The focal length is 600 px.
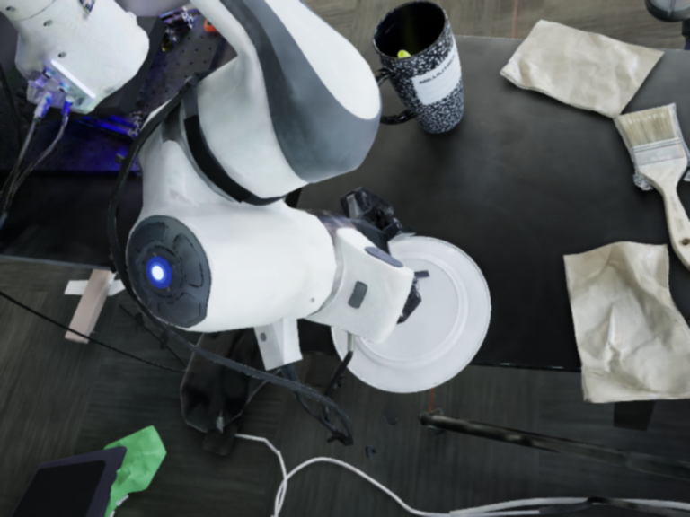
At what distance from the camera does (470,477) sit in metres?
1.257

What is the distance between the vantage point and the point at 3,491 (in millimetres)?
1683

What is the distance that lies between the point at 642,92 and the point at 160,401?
1375 mm

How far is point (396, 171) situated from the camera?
790 millimetres

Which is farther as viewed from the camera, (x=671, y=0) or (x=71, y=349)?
(x=71, y=349)

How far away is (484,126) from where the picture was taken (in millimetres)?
770

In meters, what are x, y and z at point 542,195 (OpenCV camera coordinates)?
(0.230, -0.074, 0.700)

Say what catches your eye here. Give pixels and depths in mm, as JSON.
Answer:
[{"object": "paint brush", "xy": [648, 131], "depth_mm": 671}, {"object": "beige cloth", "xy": [621, 347], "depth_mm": 592}]

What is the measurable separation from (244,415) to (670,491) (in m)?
0.944

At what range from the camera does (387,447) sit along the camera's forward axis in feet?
4.417

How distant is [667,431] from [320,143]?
3.619 ft

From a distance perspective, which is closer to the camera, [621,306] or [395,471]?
[621,306]

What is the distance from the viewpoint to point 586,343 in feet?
1.994

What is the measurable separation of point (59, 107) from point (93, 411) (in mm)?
1061

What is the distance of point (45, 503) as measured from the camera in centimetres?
158.1

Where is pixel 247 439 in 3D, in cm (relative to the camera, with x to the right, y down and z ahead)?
(-24.0, 44.5, 147.9)

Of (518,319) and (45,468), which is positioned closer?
(518,319)

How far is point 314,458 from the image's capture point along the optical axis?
1.398 metres
